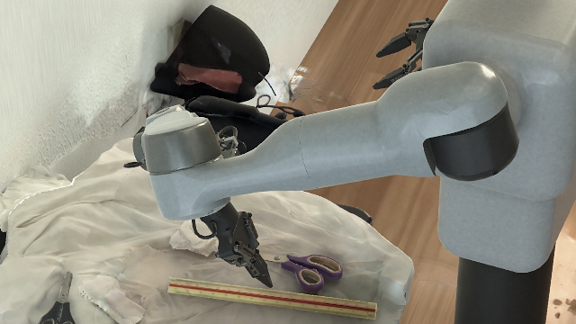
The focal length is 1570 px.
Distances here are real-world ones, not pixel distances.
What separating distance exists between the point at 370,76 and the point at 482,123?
2.434m

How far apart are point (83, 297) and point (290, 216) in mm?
380

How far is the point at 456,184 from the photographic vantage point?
2.000m

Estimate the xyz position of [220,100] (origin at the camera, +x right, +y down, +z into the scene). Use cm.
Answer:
(-12.7, -11.7, 297.2)

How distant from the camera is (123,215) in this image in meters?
2.549

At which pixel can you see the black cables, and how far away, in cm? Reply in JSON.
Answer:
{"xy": [297, 114], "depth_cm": 292.6}

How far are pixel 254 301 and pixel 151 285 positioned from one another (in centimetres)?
16.6

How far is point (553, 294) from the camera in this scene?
349.8 cm

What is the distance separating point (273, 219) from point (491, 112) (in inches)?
33.91

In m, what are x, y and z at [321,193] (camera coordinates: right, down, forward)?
(0.081, 0.075, 3.785)

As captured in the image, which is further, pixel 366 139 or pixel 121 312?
pixel 121 312

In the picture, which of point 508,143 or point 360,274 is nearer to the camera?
point 508,143

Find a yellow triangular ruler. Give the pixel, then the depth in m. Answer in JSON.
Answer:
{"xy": [343, 304], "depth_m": 2.388}

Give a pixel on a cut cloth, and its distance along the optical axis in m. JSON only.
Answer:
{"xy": [131, 314], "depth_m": 2.381}

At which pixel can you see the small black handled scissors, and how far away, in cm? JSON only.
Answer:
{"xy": [49, 316], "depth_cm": 234.9}

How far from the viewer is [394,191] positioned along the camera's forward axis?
3.790 metres

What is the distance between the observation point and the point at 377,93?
4.117m

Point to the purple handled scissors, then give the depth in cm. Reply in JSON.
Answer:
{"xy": [316, 272], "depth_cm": 244.5}

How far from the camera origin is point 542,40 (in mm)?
1813

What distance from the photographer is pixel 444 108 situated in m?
1.745

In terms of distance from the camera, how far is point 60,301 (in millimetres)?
2380

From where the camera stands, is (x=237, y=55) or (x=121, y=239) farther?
(x=237, y=55)
